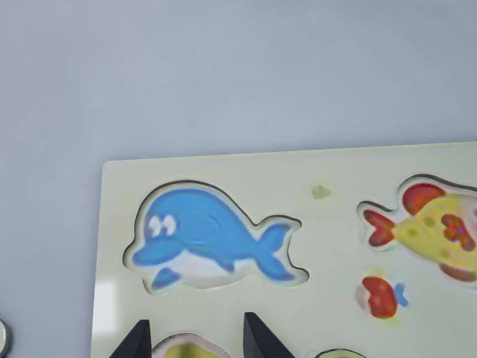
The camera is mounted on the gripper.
nearer to end effector pixel (48, 135) vs pixel (223, 302): pixel (223, 302)
sideways alignment to pixel (147, 317): left: 1.9 centimeters
remaining stroke from the gripper tips to pixel (147, 317): 2.5 centimeters
